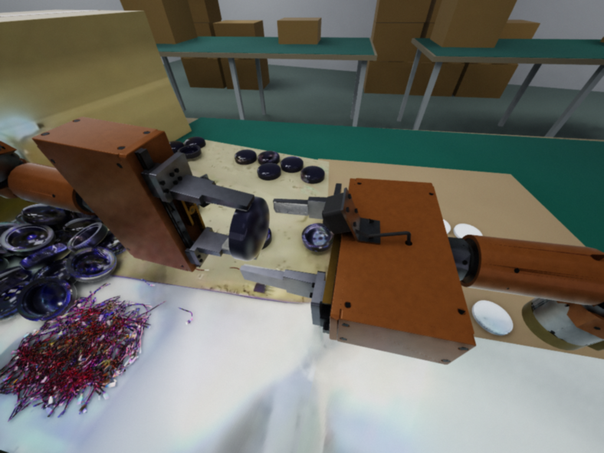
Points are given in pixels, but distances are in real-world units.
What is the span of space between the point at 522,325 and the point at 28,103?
0.989m

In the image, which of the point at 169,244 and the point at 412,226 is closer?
the point at 412,226

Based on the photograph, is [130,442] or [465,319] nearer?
[465,319]

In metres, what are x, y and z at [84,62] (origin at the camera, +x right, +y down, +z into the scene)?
(-0.521, -0.391, 0.538)

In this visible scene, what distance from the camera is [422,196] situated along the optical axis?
21.5cm

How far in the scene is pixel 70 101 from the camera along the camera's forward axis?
52.5cm

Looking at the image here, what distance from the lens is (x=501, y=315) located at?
1.090 feet

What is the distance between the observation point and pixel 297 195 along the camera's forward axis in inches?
21.32

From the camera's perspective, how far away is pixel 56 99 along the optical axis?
19.85 inches

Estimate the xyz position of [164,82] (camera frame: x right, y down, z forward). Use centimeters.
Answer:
(-43.1, -45.1, 70.7)

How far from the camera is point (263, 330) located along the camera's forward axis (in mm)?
328

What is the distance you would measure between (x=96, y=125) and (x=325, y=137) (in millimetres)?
659

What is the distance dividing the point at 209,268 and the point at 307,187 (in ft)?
0.971

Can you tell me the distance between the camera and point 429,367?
29.4 cm

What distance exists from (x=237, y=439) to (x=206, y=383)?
2.82 inches

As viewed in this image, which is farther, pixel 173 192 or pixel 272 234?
pixel 272 234

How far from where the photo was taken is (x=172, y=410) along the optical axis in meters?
0.266
